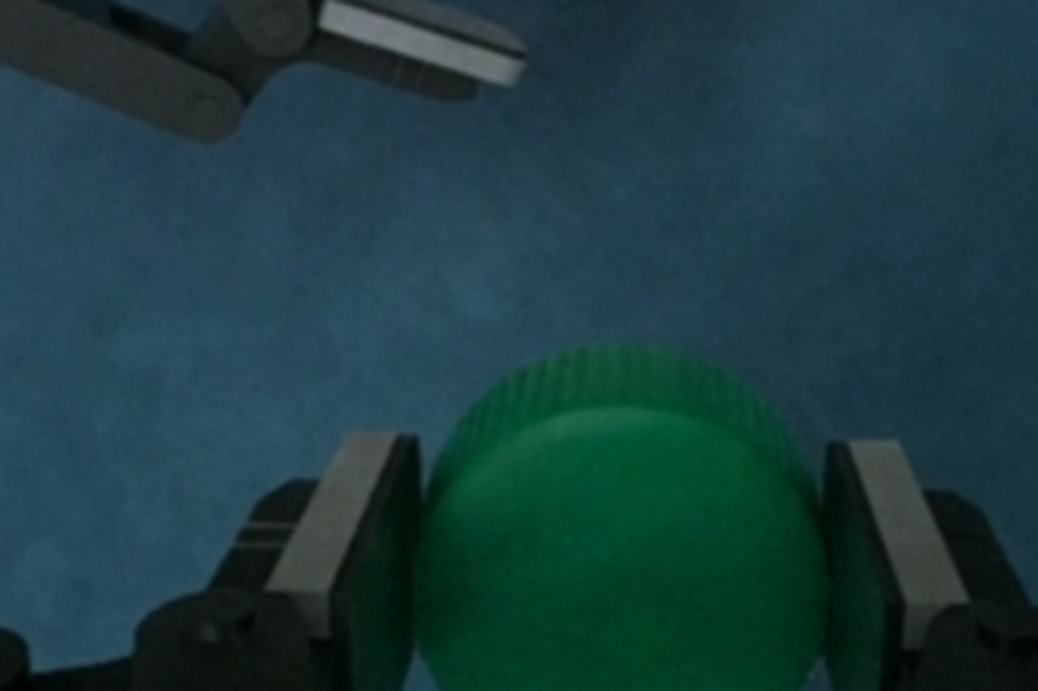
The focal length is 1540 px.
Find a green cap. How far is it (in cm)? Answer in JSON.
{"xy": [611, 495], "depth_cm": 14.3}
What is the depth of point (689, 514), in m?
0.143
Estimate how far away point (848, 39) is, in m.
0.370
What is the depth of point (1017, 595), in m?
0.128
